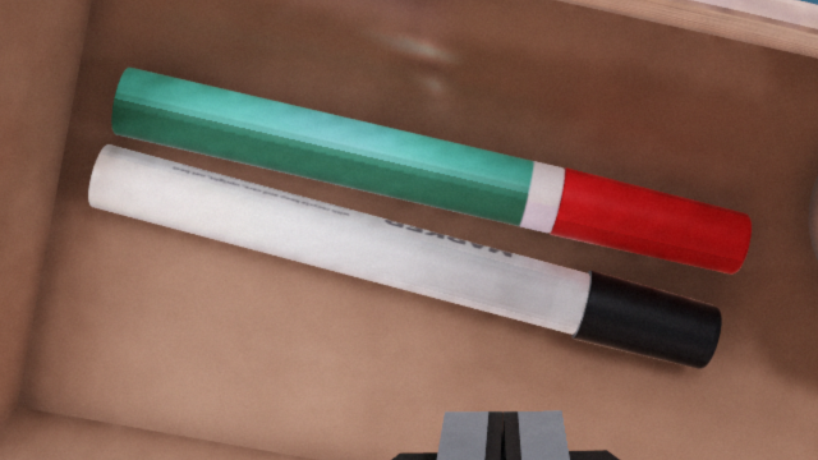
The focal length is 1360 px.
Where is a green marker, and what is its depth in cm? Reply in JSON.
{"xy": [463, 173], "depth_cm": 29.7}
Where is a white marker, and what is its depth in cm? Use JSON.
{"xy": [372, 240], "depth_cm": 30.0}
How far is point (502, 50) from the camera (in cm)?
30.7
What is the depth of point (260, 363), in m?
0.32
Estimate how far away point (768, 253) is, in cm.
32.0
